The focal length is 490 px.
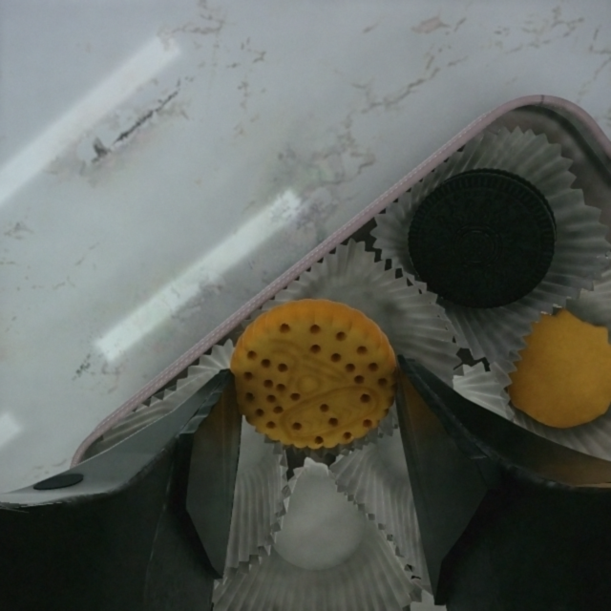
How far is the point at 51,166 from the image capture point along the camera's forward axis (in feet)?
0.636

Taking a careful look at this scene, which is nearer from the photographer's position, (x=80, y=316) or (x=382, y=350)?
(x=382, y=350)

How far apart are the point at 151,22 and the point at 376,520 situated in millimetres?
198

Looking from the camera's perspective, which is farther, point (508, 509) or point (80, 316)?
point (80, 316)

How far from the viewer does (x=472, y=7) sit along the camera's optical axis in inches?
7.08

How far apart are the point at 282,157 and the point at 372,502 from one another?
130 millimetres

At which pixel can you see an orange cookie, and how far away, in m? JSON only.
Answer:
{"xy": [315, 365], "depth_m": 0.133}

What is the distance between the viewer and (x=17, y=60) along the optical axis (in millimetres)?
191

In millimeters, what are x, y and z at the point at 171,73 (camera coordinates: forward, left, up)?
(188, 51, 89)

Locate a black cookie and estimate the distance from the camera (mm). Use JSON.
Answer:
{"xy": [503, 241], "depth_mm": 157}

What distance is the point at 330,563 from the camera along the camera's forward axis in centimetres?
20.0

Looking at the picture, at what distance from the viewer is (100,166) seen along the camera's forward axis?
7.59 inches

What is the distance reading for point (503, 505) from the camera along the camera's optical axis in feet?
0.237

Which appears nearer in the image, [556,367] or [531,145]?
[531,145]

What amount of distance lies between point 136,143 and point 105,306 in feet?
0.215

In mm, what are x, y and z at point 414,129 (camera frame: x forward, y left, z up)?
(185, -41, 66)

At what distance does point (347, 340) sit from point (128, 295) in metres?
0.107

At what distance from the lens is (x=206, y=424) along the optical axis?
103 mm

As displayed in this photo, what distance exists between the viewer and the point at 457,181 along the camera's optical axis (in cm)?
15.5
